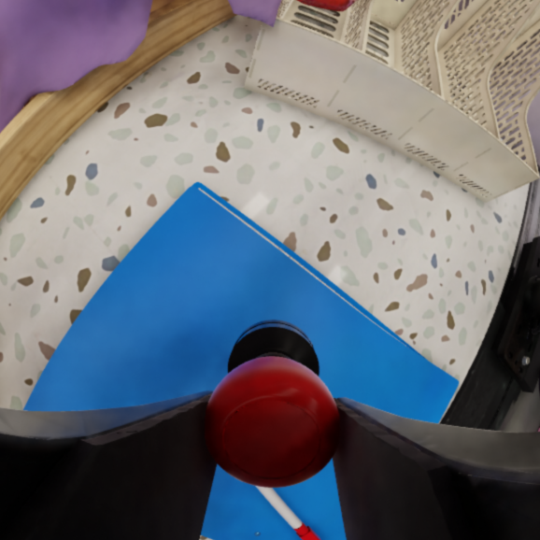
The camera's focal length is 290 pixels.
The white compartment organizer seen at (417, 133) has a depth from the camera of 23.9 centimeters.
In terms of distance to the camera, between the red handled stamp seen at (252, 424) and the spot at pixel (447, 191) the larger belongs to the spot at pixel (447, 191).
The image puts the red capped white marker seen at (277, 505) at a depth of 17.6 centimeters.
